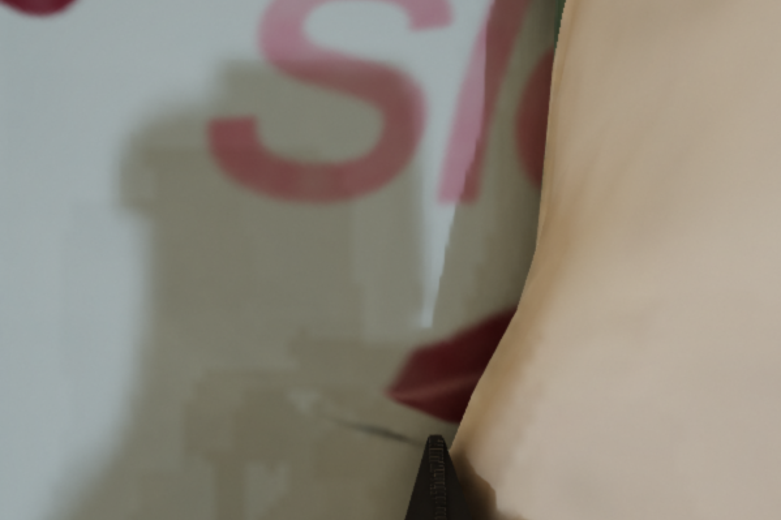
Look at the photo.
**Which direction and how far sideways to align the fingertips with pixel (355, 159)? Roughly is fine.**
Left by 2 cm.

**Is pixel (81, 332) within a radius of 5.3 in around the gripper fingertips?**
Yep.

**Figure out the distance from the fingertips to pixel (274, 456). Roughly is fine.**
5 cm.

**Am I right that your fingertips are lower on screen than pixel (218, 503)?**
Nope.

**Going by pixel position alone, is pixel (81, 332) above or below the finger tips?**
Above.

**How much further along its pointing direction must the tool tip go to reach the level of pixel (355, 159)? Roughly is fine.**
7 cm.

